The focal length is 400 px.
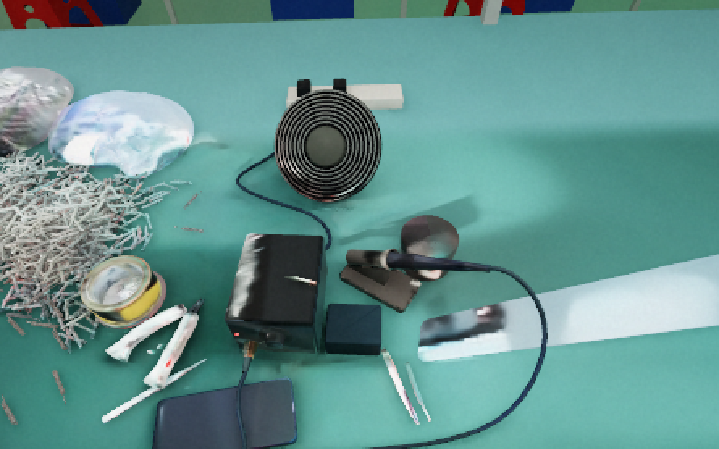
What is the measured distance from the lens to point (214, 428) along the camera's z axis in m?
0.465

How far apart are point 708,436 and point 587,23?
1.133 m

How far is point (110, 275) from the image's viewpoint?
0.600 m

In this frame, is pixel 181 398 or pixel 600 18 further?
pixel 600 18

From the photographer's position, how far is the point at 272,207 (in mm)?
733

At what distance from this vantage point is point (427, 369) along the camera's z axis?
532 mm

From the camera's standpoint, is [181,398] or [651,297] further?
[651,297]

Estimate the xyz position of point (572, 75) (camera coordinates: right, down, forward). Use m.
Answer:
(0.515, -0.358, 1.038)

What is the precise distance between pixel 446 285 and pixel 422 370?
0.480ft

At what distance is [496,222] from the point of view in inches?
28.01

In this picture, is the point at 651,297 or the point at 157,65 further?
the point at 157,65

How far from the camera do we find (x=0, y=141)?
32.02 inches

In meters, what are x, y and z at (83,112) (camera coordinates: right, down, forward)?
(-0.613, -0.245, 0.894)

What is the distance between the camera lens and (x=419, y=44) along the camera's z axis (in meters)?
1.148

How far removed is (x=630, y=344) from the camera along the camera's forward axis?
0.559m

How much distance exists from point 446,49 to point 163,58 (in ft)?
2.479

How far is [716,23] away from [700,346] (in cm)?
111.5
